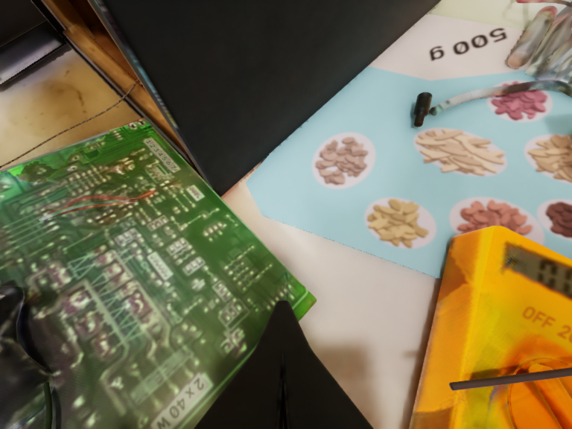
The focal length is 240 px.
Is my end effector aligned on the small black cylinder inside 2 in? nope
What do the fingertips have to move, sideways, up/down and forward/back, to reach the cable located at [515, 88]? Estimate: 6.6 in to the right, 3.6 in up and 4.6 in forward.
Tell me whether the spot at [246, 142] is left or right of the end effector. Hmm, left.
which closer to fingertip, the spot at [373, 16] or the spot at [363, 175] The spot at [363, 175] is closer.
In the gripper's frame of reference, is the spot at [246, 142] up or down from the jaws' axis, and how much? It's 2.4 in up.
